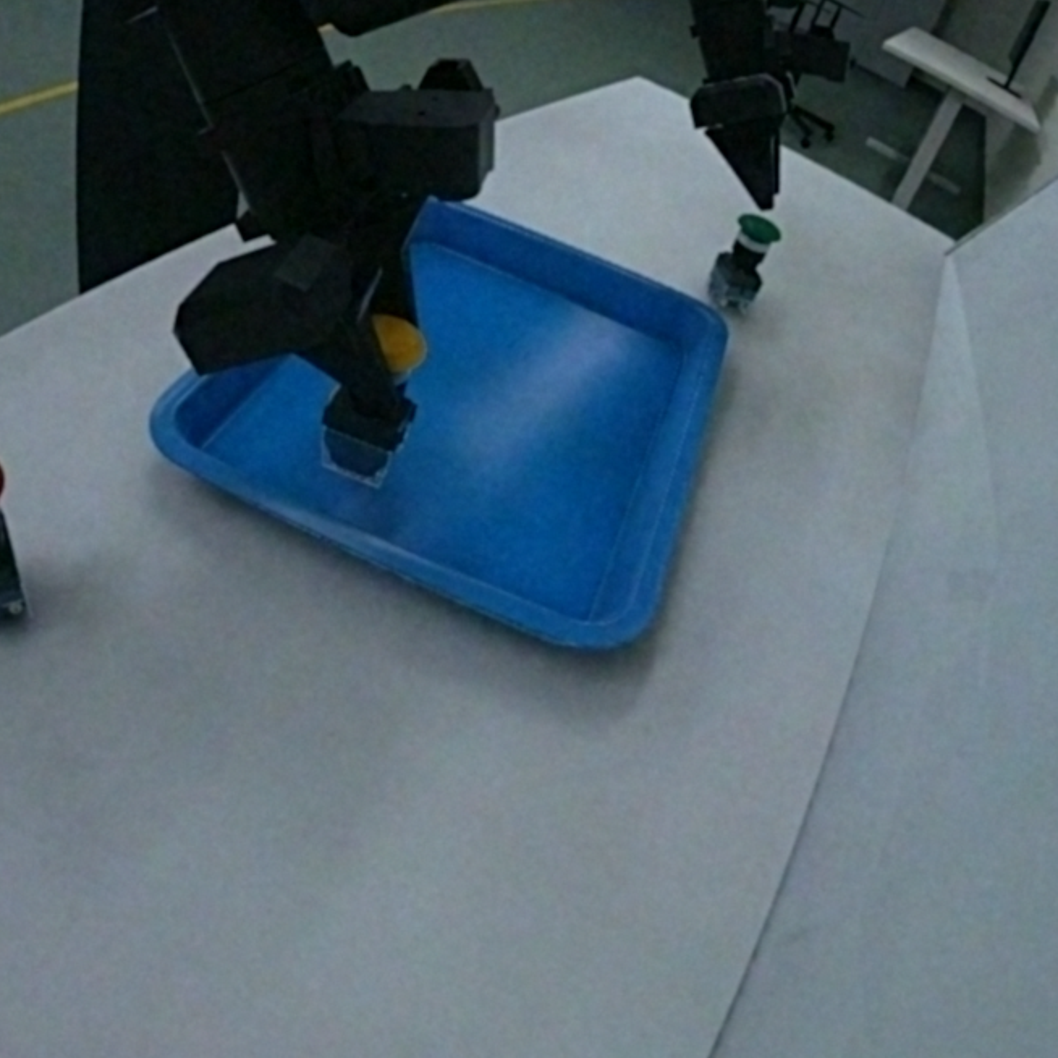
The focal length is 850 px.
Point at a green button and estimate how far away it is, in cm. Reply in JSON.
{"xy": [723, 288], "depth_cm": 69.7}
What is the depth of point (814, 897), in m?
0.321
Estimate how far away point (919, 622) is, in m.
0.443
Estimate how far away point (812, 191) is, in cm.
103.7
